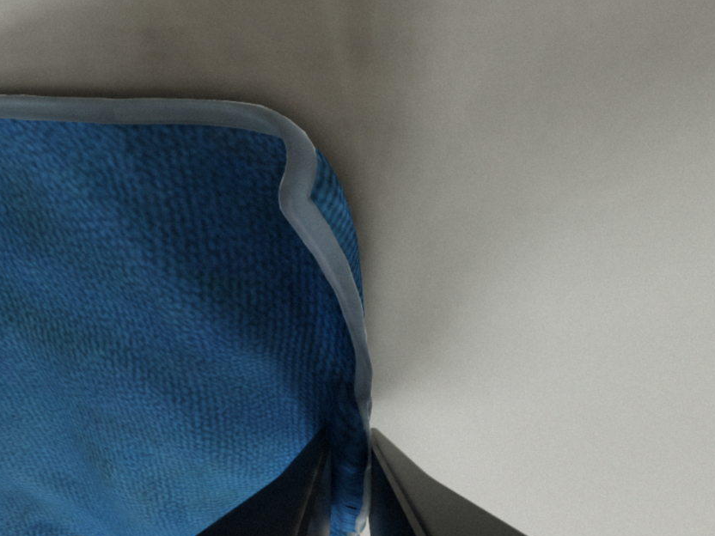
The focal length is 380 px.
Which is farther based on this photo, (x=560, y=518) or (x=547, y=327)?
(x=560, y=518)

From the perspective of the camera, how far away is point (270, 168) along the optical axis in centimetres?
6.4

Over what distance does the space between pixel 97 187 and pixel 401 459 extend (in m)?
0.071

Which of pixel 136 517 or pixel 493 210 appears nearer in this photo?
pixel 493 210

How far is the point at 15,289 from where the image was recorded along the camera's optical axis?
0.273 feet

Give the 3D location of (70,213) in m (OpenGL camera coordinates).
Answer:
(-0.054, 0.010, -0.069)

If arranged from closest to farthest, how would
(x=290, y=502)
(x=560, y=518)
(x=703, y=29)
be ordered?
1. (x=290, y=502)
2. (x=703, y=29)
3. (x=560, y=518)

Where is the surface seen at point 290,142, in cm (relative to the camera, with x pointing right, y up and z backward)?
(-1.0, 1.8, -5.3)

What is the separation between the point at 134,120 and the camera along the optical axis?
0.057 metres

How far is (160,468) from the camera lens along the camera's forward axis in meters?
0.102

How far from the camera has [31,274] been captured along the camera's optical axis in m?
0.080

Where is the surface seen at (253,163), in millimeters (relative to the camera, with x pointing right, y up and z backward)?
(-18, 18, -63)

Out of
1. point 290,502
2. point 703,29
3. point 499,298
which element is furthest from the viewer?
point 499,298

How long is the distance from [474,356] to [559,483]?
0.070m

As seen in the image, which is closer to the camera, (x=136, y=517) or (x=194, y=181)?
(x=194, y=181)

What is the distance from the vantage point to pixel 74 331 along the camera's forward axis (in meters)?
0.085

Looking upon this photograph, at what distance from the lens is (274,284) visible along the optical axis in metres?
0.075

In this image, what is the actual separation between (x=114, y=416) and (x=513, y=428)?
0.113 meters

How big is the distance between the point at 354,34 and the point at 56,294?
0.082 metres

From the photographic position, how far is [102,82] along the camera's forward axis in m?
0.067

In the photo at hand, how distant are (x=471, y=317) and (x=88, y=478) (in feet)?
0.423

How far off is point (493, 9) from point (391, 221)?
0.135ft

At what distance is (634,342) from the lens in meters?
0.103
